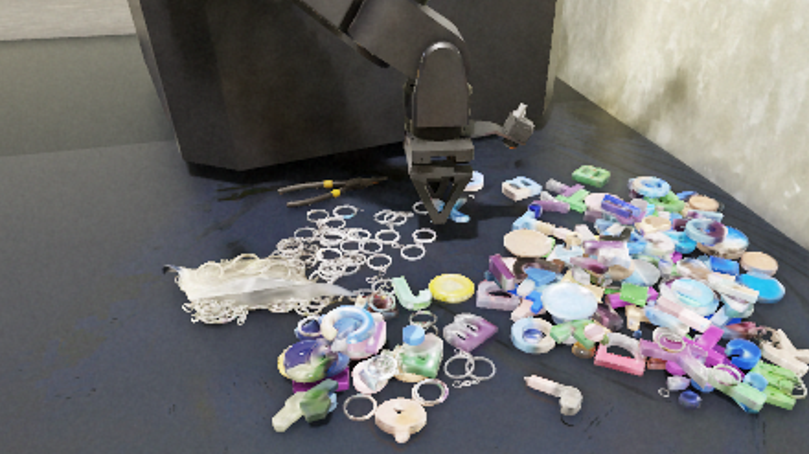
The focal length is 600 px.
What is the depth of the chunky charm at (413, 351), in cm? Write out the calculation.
True size ≈ 4.3 cm
Edges: (395, 348), (441, 357)
Apparent size = √((441 - 395)² + (357 - 348)²) = 47 px
Distance = focal length · true size / apparent size = 600 · 4.3 / 47 = 54.9 cm
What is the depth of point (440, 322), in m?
0.60
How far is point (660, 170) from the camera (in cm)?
89.6
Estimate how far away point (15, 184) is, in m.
0.79
